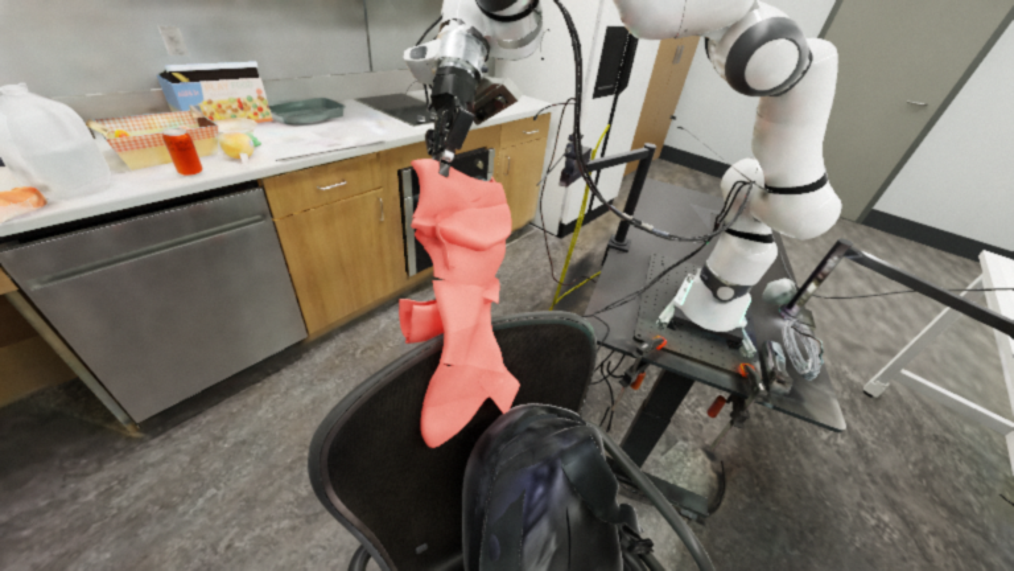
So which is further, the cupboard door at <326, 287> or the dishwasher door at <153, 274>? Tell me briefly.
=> The cupboard door is further away.
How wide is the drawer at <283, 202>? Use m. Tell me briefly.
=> Around 0.147 m, I'd say.
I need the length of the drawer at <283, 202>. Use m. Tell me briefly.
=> About 0.452 m.
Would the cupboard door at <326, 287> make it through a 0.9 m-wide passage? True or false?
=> True.
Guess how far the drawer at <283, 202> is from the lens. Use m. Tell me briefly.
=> About 1.368 m.
